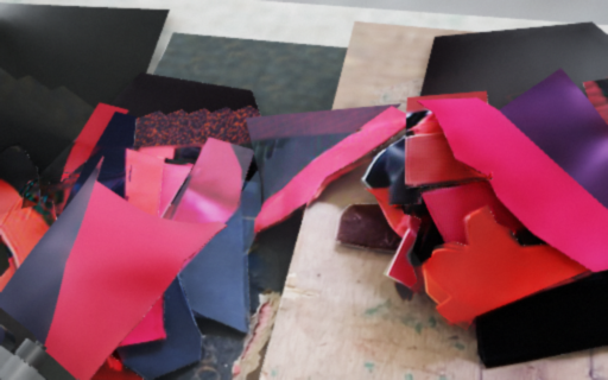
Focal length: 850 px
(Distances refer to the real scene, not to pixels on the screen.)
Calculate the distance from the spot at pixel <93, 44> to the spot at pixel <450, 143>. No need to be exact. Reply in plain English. Between the spot at pixel <93, 44> and the spot at pixel <450, 143>, the distance is 44 centimeters.
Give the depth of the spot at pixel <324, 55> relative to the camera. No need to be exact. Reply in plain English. Looking through the camera, the spot at pixel <324, 55> is about 85 centimeters away.
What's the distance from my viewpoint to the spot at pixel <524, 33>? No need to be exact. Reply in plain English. From the viewpoint of this photo, the spot at pixel <524, 33> is 76 centimeters away.
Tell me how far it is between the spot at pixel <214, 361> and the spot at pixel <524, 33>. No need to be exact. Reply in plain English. The straight-line distance between the spot at pixel <214, 361> and the spot at pixel <524, 33> is 39 centimeters.
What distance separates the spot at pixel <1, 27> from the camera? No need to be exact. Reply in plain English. From the lens, the spot at pixel <1, 27> is about 83 centimeters away.
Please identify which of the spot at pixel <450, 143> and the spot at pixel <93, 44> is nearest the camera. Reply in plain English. In the depth comparison of the spot at pixel <450, 143> and the spot at pixel <93, 44>, the closer one is the spot at pixel <450, 143>.
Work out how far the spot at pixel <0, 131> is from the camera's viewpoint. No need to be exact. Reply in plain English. Seen from the camera, the spot at pixel <0, 131> lies at a depth of 77 centimeters.
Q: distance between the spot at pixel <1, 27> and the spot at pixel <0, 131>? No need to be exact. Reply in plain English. The spot at pixel <1, 27> and the spot at pixel <0, 131> sit about 12 centimeters from each other.
